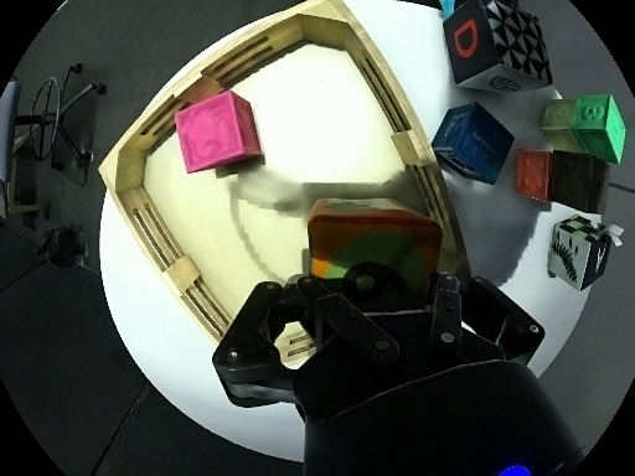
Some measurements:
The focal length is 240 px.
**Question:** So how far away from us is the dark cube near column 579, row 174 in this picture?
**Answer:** 118 mm

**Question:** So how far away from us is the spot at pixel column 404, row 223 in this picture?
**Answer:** 125 mm

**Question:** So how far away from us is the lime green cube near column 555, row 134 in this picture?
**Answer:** 169 mm

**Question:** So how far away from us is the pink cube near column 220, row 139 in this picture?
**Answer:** 161 mm

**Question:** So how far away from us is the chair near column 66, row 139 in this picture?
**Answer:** 723 mm

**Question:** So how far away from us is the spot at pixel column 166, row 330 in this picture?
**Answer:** 305 mm

